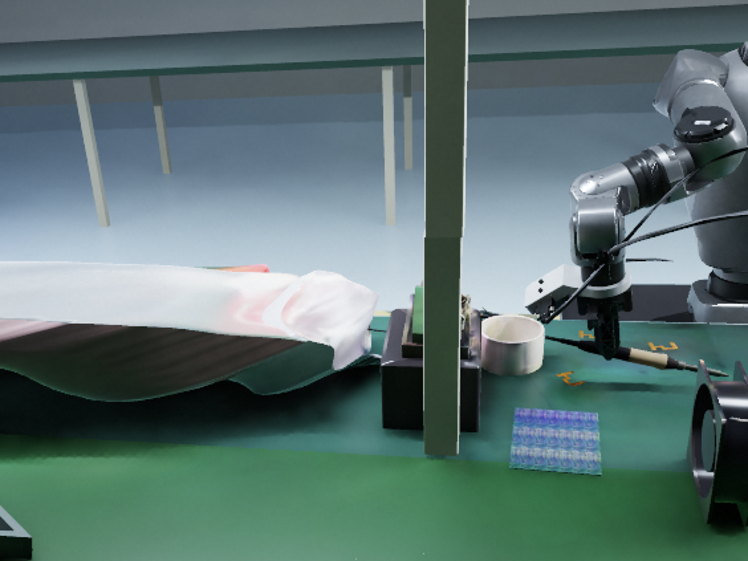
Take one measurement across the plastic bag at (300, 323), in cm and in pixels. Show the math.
Physical size ≈ 12.9 cm
Endpoints: (289, 286), (317, 379)
Size in the image = √((317 − 289)² + (379 − 286)²) = 97 px
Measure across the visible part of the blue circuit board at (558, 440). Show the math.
Physical size ≈ 9.7 cm
Endpoints: (512, 437), (599, 444)
Size in the image = √((599 − 512)² + (444 − 437)²) = 87 px
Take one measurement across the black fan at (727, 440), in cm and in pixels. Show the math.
Physical size ≈ 14.7 cm
Endpoints: (719, 502), (738, 360)
Size in the image = √((738 − 719)² + (502 − 360)²) = 143 px
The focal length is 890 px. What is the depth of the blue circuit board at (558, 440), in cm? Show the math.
Distance = focal length × physical size ÷ size in the image = 890 × 9.7 ÷ 87 = 99.2 cm
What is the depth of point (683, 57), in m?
1.128
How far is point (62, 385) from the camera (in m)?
1.087
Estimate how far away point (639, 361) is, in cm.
108.9
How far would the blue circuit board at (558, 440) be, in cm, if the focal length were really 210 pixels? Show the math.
Distance = focal length × physical size ÷ size in the image = 210 × 9.7 ÷ 87 = 23.4 cm
